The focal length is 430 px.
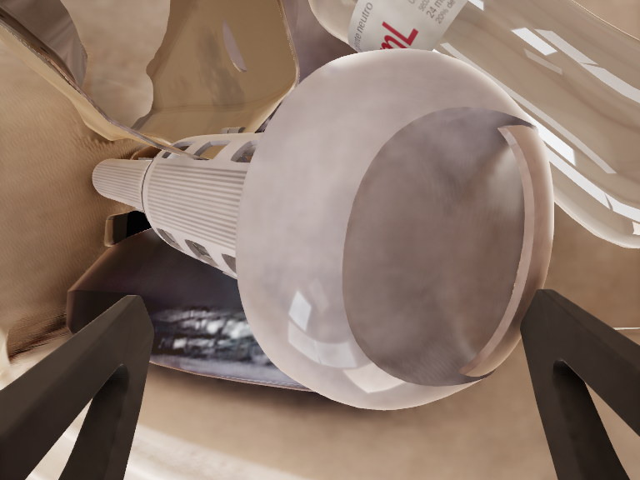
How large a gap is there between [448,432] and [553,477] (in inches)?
1.50

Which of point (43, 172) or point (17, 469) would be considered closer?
point (17, 469)

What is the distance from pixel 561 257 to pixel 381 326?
155 millimetres

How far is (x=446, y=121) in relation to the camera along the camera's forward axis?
0.097 metres

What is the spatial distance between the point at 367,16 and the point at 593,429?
0.151 meters

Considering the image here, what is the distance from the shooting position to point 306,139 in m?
0.093

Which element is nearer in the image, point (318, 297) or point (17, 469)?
point (17, 469)

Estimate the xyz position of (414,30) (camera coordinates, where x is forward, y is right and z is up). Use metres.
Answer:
(0.157, 0.035, 0.077)

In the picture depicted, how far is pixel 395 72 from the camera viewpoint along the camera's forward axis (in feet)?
0.318

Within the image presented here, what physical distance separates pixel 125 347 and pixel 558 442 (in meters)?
0.091

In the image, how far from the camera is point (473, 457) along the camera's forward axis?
0.138 meters

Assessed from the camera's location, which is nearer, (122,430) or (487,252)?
(122,430)

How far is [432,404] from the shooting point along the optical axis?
0.174 meters

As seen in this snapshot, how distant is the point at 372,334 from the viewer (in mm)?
98

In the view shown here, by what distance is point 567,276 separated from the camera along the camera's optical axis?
0.699 feet

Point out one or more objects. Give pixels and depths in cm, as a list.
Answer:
- gray slotted column (352, 222): 8.9 cm

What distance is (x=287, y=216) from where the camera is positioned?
9.1 cm

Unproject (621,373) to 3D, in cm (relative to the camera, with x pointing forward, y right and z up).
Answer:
(6.8, 4.8, -2.1)
